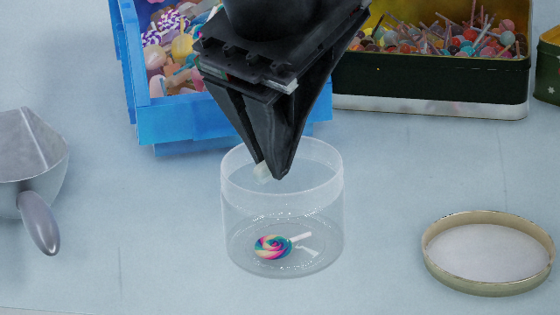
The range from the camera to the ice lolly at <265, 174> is 67 cm.
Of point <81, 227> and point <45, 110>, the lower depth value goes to point <81, 227>.
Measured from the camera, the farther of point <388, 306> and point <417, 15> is point <417, 15>.
